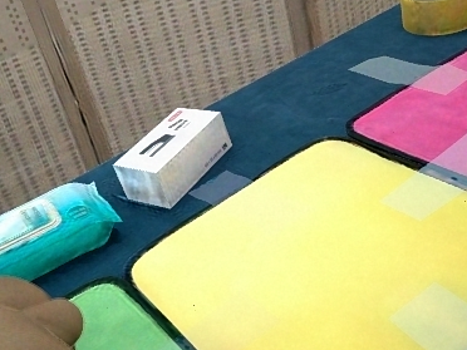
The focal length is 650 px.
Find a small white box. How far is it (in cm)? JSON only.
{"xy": [163, 151], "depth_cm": 70.8}
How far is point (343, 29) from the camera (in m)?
1.394
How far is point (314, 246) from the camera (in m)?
0.579
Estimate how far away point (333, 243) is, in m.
0.575
